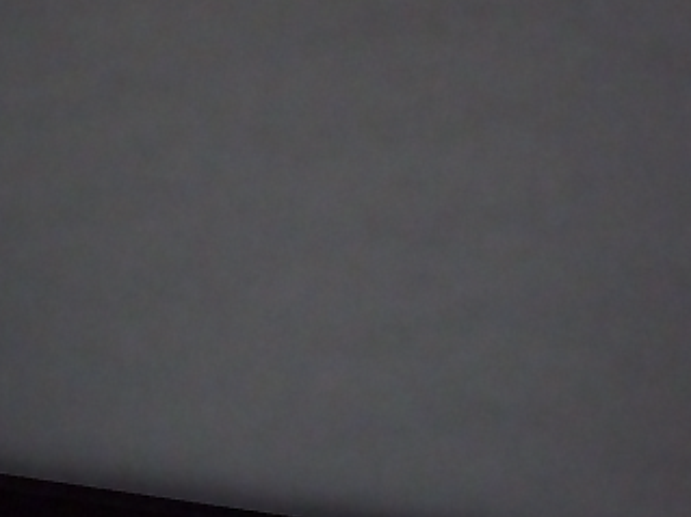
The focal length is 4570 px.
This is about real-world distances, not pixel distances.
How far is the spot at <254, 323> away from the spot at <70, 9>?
Roughly 7.0 centimetres.
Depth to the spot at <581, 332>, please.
Roughly 77.0 centimetres.
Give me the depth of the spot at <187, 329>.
Roughly 79.1 centimetres.
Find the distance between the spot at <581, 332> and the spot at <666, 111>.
Roughly 5.1 centimetres.
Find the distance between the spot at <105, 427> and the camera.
Roughly 81.1 centimetres.
